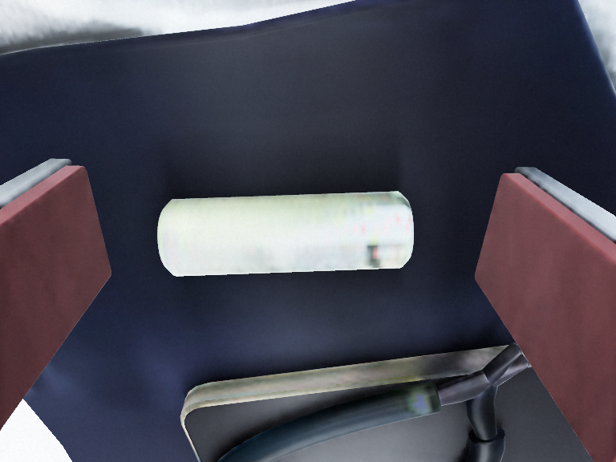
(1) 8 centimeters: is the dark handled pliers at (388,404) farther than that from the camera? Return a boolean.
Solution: True
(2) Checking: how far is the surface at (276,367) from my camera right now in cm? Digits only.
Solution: 15.1
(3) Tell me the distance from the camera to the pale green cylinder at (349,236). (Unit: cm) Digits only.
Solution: 10.1
